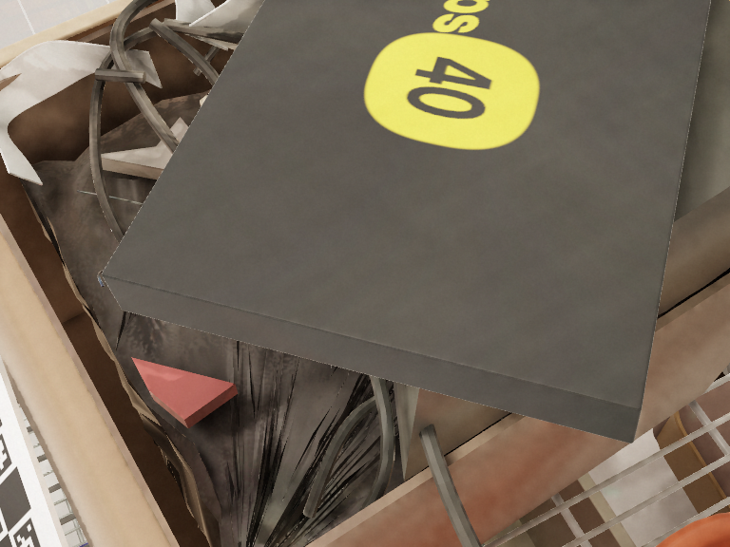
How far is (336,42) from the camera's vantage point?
0.343m

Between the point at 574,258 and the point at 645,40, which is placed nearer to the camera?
the point at 574,258

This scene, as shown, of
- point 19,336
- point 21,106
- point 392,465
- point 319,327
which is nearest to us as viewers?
point 319,327

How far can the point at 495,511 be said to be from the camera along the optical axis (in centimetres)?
44.6

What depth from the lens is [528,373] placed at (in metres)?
0.249

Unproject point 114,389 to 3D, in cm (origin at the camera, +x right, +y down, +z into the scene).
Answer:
(-14.7, 6.9, 54.2)

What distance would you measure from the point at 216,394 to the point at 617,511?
1.001 m

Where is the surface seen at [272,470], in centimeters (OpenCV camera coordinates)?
(-3.7, 7.8, 36.6)

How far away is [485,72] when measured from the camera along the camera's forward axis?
323 mm

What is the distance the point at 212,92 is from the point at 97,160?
0.077 metres

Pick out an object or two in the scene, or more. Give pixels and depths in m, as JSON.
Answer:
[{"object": "pinkish-red wedge", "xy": [192, 407], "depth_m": 0.351}, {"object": "grey rod", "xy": [453, 506], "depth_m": 0.311}]

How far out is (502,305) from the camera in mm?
263

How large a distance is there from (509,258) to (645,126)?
0.227 feet

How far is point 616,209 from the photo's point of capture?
0.914 feet

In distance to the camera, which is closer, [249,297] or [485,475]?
[249,297]

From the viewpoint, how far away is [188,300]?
28.1 centimetres

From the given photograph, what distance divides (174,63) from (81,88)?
1.90 inches

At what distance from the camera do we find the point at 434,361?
256 millimetres
